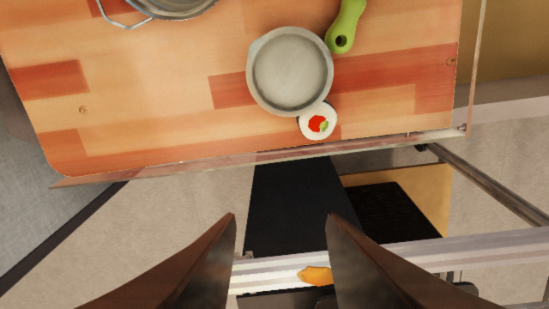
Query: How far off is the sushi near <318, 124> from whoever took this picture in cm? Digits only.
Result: 25.0
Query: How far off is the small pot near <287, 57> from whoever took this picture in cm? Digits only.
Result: 23.5
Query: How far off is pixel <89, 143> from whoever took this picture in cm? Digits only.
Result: 28.8
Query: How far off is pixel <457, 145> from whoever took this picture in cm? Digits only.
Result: 84.9
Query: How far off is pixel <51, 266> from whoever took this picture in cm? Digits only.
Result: 100.4
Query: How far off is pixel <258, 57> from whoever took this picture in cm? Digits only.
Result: 23.5
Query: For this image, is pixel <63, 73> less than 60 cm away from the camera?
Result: yes
